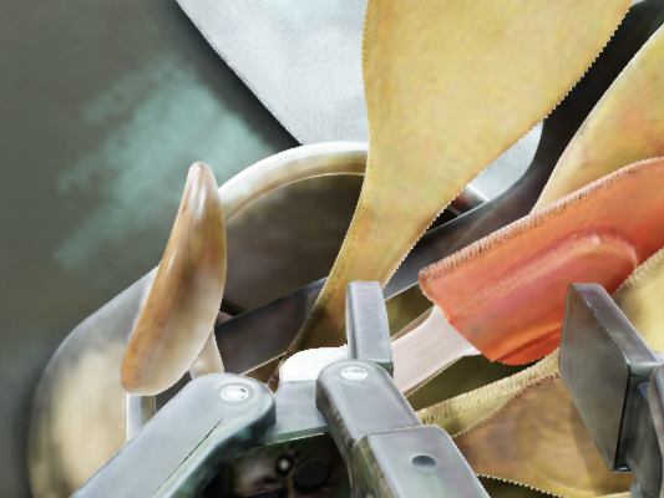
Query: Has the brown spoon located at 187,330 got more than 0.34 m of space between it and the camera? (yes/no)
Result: No
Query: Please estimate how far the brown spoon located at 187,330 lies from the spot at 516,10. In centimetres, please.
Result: 10.7
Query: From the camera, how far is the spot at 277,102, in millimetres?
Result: 388
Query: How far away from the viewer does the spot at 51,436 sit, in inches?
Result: 10.3
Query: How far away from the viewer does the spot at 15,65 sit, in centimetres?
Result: 34.2
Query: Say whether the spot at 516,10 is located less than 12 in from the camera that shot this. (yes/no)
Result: Yes
